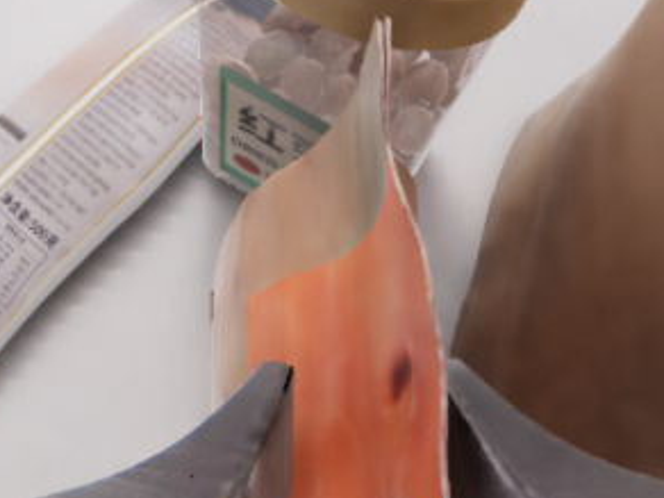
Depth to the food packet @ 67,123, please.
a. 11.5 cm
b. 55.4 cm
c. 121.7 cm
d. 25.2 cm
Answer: d. 25.2 cm
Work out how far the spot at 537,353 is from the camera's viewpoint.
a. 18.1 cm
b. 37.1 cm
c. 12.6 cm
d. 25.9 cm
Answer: a. 18.1 cm
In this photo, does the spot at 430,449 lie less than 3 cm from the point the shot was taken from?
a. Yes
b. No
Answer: b. No
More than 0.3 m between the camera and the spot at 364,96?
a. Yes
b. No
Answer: b. No
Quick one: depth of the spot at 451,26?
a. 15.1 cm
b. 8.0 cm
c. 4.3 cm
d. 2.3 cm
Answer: a. 15.1 cm
